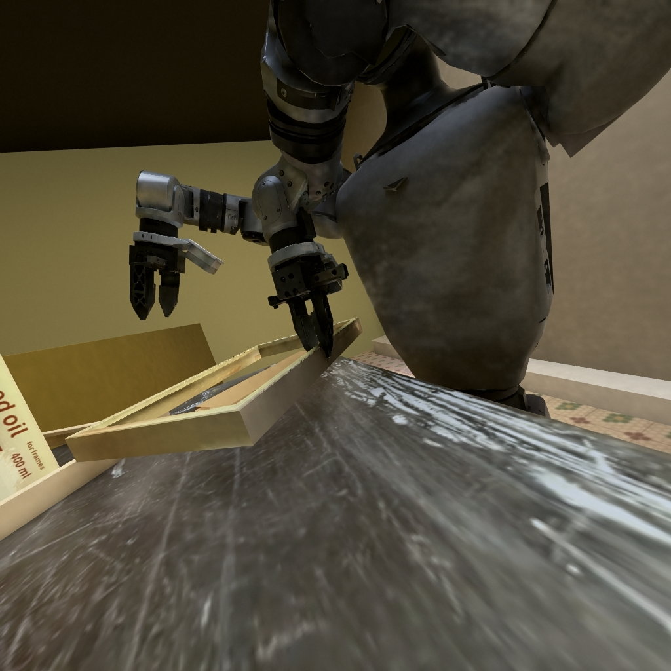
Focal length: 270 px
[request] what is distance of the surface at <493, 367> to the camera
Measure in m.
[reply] Around 0.297 m
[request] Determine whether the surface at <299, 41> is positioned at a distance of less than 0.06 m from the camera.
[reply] No
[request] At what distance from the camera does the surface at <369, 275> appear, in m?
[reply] Around 0.327 m
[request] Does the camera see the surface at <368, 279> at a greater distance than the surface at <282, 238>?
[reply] Yes
